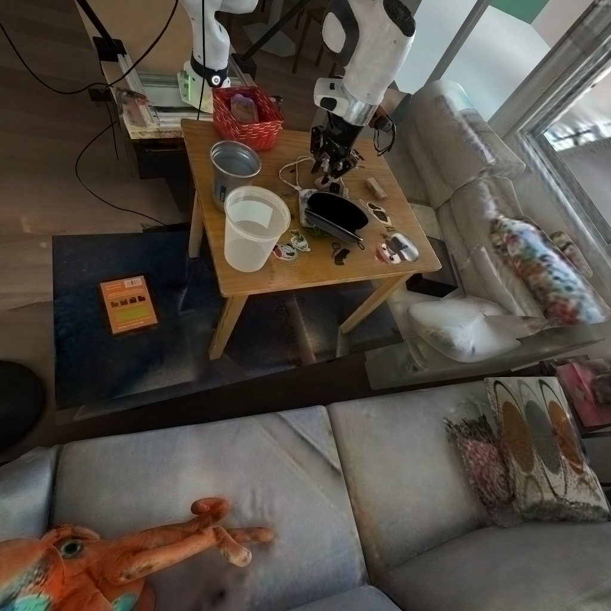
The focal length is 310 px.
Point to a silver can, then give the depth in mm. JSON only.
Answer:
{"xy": [241, 165], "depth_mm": 669}

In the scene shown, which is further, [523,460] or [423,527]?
[523,460]

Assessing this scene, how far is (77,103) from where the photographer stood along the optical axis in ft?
6.14

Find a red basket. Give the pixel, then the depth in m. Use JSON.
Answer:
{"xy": [230, 129], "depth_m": 0.756}

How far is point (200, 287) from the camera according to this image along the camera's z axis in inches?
46.42

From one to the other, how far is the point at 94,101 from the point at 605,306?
2883mm

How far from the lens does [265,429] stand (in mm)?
1076

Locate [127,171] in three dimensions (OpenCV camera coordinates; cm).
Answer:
(-101.4, -76.2, 177.7)

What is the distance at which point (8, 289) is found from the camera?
1323mm

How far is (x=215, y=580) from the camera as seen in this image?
82.8cm

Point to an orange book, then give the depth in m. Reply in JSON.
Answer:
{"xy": [130, 304], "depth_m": 1.062}

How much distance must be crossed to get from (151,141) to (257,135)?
0.56m

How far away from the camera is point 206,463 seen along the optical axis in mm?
963

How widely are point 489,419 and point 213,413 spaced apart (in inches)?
48.47

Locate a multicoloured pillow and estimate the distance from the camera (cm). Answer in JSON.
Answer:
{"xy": [538, 269], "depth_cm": 148.3}

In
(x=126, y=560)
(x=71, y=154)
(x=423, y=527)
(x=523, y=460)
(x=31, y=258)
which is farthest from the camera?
(x=71, y=154)

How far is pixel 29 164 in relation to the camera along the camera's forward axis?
5.250 ft

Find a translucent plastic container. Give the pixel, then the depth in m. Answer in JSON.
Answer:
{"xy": [259, 209], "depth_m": 0.616}

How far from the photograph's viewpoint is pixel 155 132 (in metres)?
1.07

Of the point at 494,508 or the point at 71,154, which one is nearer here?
the point at 494,508

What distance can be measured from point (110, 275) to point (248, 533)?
3.032ft

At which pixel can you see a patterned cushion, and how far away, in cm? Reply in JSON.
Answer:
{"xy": [531, 451], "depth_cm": 115.6}

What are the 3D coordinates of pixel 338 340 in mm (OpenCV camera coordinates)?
(133, 143, 1279)
